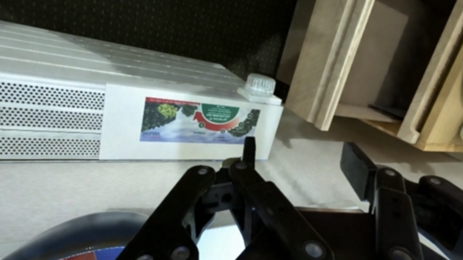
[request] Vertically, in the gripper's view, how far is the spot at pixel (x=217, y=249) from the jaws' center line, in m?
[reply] 0.173 metres down.
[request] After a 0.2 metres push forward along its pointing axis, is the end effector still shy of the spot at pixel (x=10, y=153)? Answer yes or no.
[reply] No.
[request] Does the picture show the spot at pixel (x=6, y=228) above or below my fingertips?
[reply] Below.
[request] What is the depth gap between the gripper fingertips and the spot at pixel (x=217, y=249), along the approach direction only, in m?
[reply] Roughly 0.068 metres.
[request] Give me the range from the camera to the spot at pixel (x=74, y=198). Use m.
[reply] Roughly 0.278 metres.
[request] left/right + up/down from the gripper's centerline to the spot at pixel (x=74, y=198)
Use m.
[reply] 0.252 metres to the left, 0.109 metres down.
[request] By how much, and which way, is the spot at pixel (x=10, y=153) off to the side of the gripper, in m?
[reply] 0.355 metres to the left.
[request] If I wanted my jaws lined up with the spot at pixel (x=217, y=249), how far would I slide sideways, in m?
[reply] 0.079 metres to the left.
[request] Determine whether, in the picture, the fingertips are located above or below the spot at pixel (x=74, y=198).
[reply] Above.
